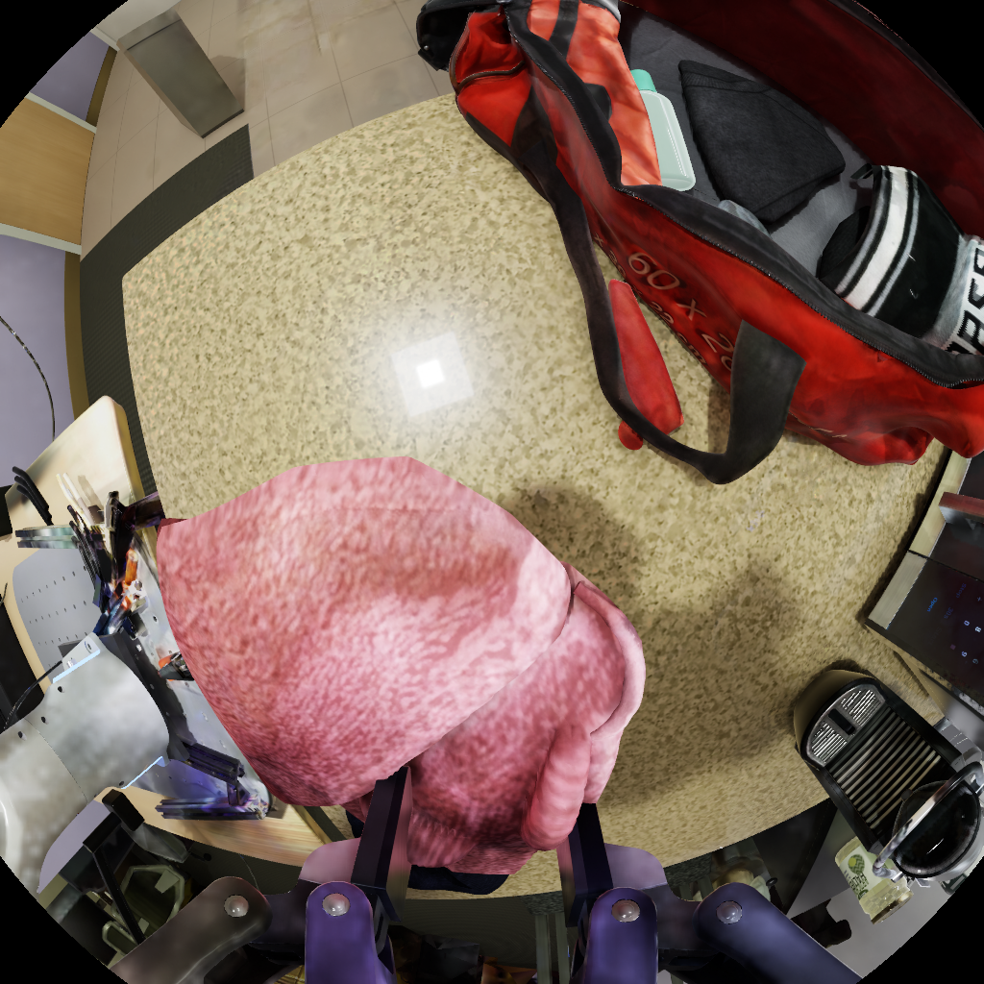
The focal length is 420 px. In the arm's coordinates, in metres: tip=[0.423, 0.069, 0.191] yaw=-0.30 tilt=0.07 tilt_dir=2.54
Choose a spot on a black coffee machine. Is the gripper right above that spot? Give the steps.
Black coffee machine: pixel (875, 741)
Where the gripper would land: (508, 554)
Gap right in the image ≈ 0.340 m
Gap up in the image ≈ -0.165 m
Image right, in the arm's axes = (cos(yaw), sin(yaw)) = (cos(-0.30), sin(-0.30)) = (0.955, -0.296)
Image up, in the arm's axes = (-sin(yaw), cos(yaw)) = (0.296, 0.955)
Move = gap right * image right + gap up * image up = 0.340 * (0.955, -0.296) + (-0.165) * (0.296, 0.955) = (0.276, -0.258) m
Goal = tip + move = (0.423, 0.069) + (0.276, -0.258) = (0.699, -0.189) m
Distance to move = sqrt(0.276^2 + (-0.258)^2) = 0.378 m
Lined up (within 0.02 m)? 0.378 >= 0.02, so no
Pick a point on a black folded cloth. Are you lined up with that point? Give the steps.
Black folded cloth: pixel (732, 119)
Where the gripper would land: (508, 554)
Gap right in the image ≈ 0.170 m
Gap up in the image ≈ 0.336 m
Image right, in the arm's axes = (cos(yaw), sin(yaw)) = (cos(-0.30), sin(-0.30)) = (0.955, -0.296)
Image up, in the arm's axes = (-sin(yaw), cos(yaw)) = (0.296, 0.955)
Move = gap right * image right + gap up * image up = 0.170 * (0.955, -0.296) + 0.336 * (0.296, 0.955) = (0.262, 0.271) m
Goal = tip + move = (0.423, 0.069) + (0.262, 0.271) = (0.685, 0.340) m
Distance to move = sqrt(0.262^2 + 0.271^2) = 0.377 m
Lined up (within 0.02 m)? 0.377 >= 0.02, so no
